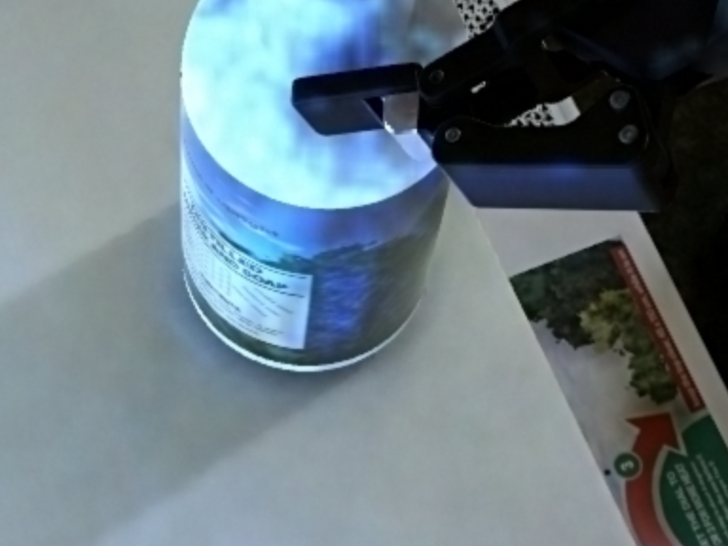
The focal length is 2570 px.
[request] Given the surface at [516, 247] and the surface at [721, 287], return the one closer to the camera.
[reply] the surface at [516, 247]
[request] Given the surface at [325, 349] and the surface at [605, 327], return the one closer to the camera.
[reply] the surface at [325, 349]
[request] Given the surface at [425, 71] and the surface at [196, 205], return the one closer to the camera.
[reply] the surface at [425, 71]
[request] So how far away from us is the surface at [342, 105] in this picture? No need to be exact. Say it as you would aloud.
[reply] twenty-seven inches
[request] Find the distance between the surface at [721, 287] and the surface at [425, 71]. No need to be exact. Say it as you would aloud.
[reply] forty-four inches
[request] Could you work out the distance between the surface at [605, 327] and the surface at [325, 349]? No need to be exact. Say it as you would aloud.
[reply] ten inches
